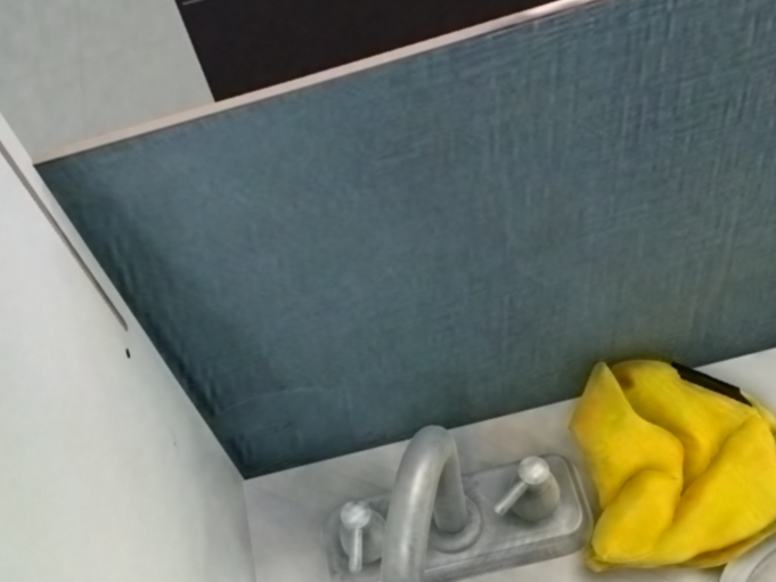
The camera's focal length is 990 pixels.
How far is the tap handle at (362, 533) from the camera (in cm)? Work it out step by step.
Physical span ≈ 3.7 cm
Edge pixels: (360, 569), (364, 502)
Span in the image = √((364 - 360)² + (569 - 502)²) = 67 px
Distance from the camera = focal length × physical span / span in the image = 990 × 3.7 / 67 = 54.7 cm
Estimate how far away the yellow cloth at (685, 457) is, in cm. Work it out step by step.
Physical span ≈ 11.7 cm
Edge pixels: (683, 365), (689, 568)
Span in the image = √((689 - 683)² + (568 - 365)²) = 203 px
Distance from the camera = focal length × physical span / span in the image = 990 × 11.7 / 203 = 57.1 cm
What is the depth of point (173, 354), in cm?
49.2
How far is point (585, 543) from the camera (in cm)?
56.8
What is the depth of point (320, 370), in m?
0.532
